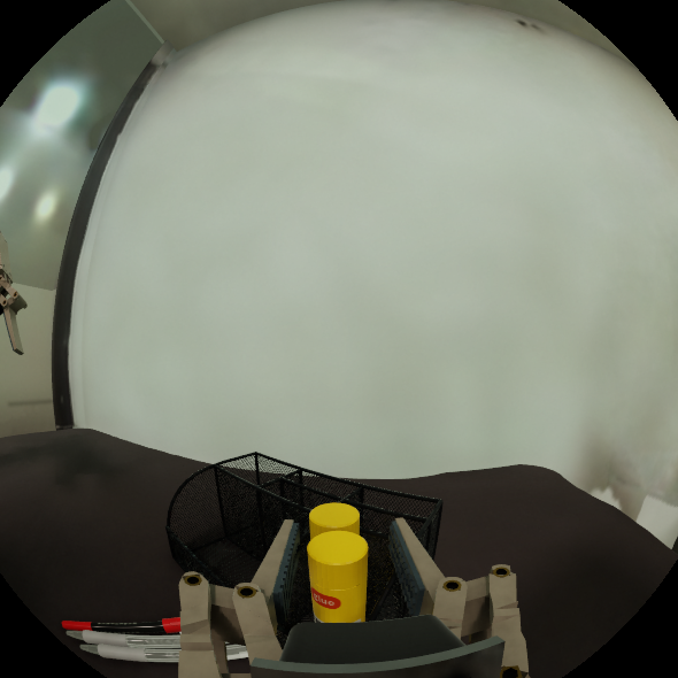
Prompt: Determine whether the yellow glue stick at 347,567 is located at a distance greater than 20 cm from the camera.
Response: no

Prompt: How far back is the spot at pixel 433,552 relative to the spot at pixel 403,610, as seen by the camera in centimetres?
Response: 4.9

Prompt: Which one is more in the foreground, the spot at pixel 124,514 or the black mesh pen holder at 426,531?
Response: black mesh pen holder at 426,531

